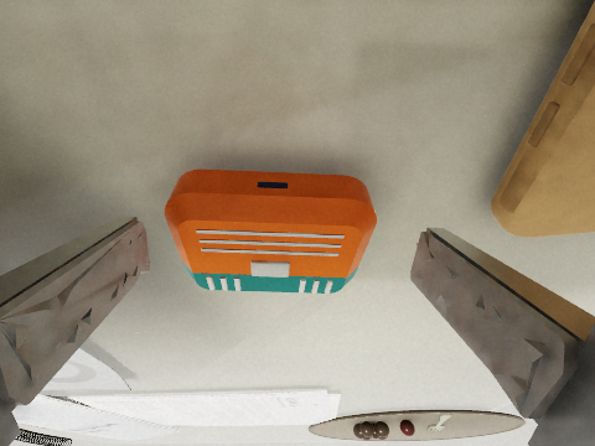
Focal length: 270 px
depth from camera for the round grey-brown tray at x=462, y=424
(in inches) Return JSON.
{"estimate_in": 16.5}
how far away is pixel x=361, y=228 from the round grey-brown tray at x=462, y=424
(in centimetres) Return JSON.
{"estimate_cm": 51.6}
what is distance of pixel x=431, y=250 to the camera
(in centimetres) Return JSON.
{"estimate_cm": 6.7}
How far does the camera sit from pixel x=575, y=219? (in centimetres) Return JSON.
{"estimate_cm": 8.6}
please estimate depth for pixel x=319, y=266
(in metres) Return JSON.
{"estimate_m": 0.083}
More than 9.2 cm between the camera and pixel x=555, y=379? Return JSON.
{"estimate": false}
